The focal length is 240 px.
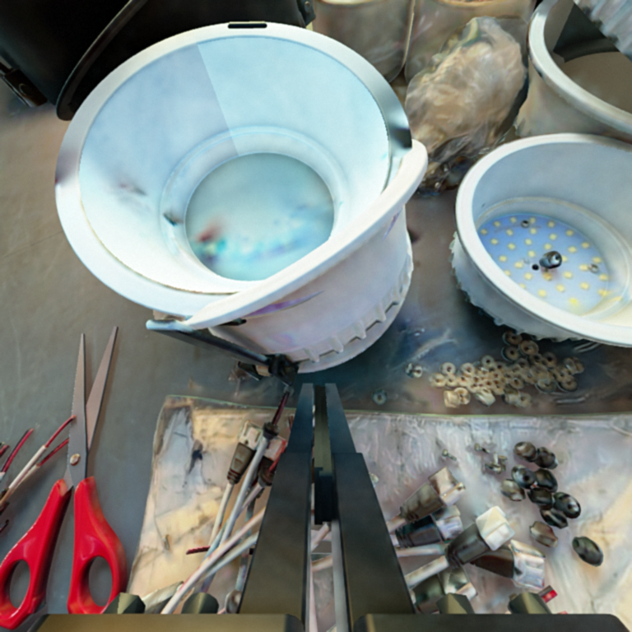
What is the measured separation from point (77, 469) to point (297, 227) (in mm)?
216

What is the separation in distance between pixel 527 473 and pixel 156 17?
26.7 cm

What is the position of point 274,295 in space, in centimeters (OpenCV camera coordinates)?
(-1.0, -0.5, 5.8)

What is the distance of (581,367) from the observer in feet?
0.463

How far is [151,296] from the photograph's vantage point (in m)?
0.072

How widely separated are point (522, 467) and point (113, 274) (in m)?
0.195

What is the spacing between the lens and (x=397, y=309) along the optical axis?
119mm

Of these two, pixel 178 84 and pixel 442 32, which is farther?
pixel 442 32

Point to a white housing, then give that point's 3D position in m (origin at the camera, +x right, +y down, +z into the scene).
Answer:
(282,337), at (-0.011, 0.007, 0.084)

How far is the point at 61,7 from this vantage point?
0.099 meters

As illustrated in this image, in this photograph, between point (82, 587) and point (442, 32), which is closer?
point (82, 587)

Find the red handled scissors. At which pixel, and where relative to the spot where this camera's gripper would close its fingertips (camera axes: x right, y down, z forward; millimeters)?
[96,535], offset (-136, 100, 51)

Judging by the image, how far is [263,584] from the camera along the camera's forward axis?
31mm

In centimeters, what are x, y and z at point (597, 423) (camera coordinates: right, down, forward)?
(15.1, 5.7, 13.0)

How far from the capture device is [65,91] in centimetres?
11.5

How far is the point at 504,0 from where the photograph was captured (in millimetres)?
158

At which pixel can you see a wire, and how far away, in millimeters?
[269, 430], 134 millimeters

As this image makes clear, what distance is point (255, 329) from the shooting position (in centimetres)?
8.0

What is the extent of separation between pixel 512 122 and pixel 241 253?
0.197 m

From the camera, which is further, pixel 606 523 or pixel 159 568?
pixel 159 568
